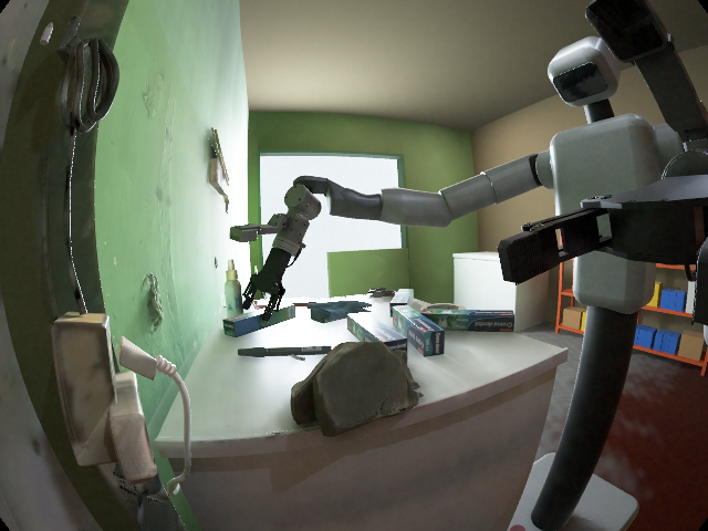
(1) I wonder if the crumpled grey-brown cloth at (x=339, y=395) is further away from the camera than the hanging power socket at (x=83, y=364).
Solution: yes
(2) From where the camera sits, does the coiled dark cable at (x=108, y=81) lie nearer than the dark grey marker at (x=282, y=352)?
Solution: yes
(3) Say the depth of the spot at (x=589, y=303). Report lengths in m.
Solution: 0.490
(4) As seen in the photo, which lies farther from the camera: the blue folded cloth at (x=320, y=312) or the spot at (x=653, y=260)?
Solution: blue folded cloth at (x=320, y=312)
